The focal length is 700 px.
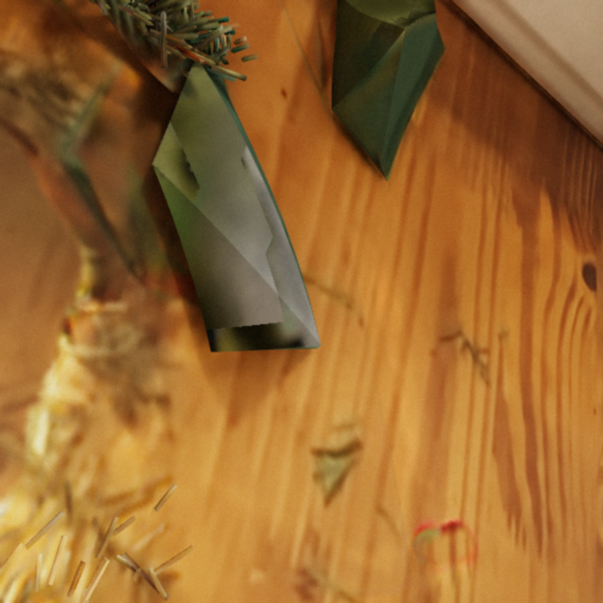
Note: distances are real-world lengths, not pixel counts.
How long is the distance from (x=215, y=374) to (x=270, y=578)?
5.7 cm

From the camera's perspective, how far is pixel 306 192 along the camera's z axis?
0.234 metres

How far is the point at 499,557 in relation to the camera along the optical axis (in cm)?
24.3

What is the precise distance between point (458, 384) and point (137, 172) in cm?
13.6

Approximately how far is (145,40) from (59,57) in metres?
0.024

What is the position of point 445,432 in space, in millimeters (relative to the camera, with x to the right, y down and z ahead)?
(50, 46, 243)

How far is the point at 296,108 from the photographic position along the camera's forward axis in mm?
241

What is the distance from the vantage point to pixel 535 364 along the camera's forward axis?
286mm

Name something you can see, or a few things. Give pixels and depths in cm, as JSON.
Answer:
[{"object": "green-grey angular slab", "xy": [264, 281], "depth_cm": 16.7}, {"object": "fir sprig", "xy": [165, 29], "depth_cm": 18.4}]

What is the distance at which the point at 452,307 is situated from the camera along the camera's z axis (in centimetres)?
26.4

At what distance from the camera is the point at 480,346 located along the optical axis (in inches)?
10.54

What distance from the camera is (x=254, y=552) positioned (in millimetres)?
187

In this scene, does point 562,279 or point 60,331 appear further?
point 562,279

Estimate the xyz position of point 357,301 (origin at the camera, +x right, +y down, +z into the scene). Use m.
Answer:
(0.019, 0.000, 0.235)

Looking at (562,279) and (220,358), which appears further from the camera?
(562,279)

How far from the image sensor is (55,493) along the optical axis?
0.161 m

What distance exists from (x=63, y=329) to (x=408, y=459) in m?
0.119

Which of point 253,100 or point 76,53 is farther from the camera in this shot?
point 253,100
